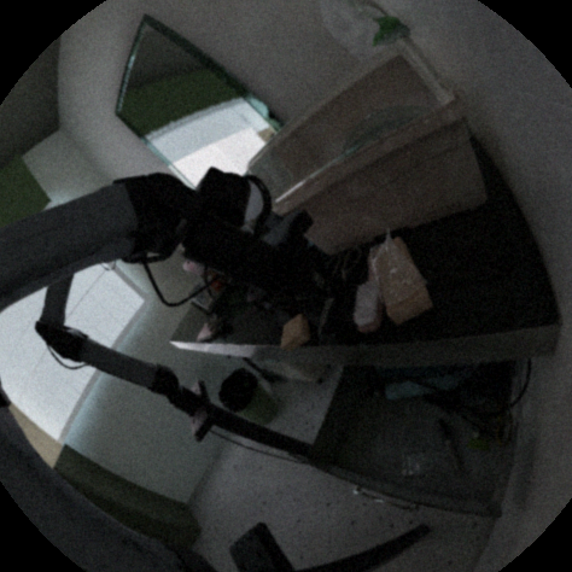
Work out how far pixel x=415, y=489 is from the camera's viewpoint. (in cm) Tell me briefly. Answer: Depth: 28.6 centimeters.
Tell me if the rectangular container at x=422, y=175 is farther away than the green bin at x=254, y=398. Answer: no
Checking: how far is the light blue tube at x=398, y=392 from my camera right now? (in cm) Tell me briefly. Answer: The light blue tube at x=398, y=392 sits about 44.1 centimeters away.
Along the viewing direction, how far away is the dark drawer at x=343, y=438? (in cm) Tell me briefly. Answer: Close to 48.7 centimeters.
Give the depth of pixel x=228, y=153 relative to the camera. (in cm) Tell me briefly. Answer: Looks like 73.7 centimeters.
